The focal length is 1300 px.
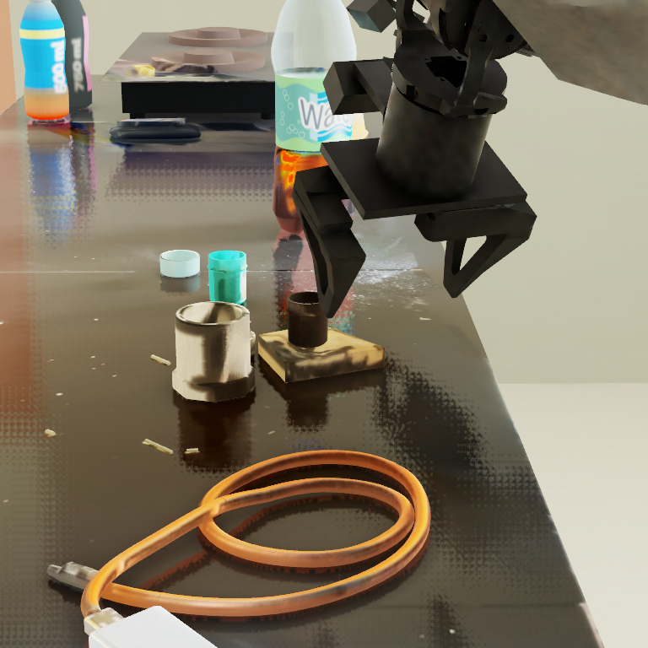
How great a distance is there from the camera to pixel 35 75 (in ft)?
6.402

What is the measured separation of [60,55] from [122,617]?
145.3 cm

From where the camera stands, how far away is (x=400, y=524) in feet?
2.455

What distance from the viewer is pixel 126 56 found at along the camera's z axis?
2.065 m

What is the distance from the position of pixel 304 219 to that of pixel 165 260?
489 millimetres

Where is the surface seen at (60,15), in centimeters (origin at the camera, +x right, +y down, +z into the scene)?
(-40.7, -47.6, 201.3)

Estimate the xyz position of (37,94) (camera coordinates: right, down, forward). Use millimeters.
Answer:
(-430, -344, 1956)

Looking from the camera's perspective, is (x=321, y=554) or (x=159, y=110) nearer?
(x=321, y=554)

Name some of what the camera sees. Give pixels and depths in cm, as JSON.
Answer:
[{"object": "pipe fitting", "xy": [196, 377], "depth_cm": 94.1}, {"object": "turquoise jar", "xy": [226, 288], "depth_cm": 114.0}, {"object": "white cap", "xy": [169, 267], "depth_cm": 122.5}, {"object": "blue bottle", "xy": [44, 40], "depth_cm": 193.1}, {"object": "wooden block", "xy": [345, 358], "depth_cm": 99.2}, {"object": "stove", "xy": [178, 59], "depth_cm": 198.2}]

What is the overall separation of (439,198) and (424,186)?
12 millimetres

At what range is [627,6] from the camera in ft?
1.787

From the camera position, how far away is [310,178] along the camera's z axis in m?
0.744

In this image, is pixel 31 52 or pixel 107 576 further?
pixel 31 52

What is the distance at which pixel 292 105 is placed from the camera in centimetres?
131.3

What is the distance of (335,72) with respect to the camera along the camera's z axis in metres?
0.787

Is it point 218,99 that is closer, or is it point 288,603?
point 288,603

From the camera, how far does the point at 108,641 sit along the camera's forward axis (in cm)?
60.5

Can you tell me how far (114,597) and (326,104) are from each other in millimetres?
732
